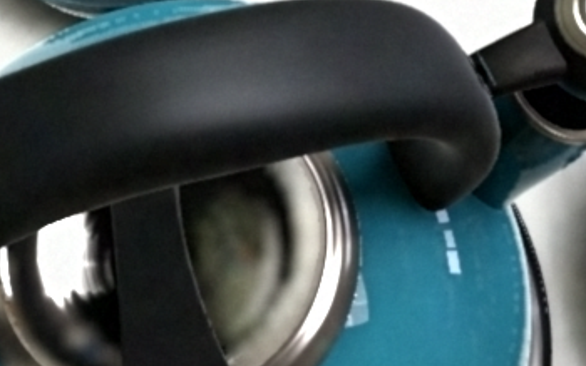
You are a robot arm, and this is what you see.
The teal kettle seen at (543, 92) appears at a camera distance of 21.0 cm.
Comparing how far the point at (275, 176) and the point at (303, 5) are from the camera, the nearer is the point at (303, 5).
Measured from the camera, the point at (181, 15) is 23.3 cm away.
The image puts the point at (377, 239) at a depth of 19.5 cm.
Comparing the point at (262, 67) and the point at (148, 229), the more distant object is the point at (148, 229).
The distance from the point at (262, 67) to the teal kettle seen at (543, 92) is 11.3 cm.
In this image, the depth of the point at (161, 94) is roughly 11.7 cm.
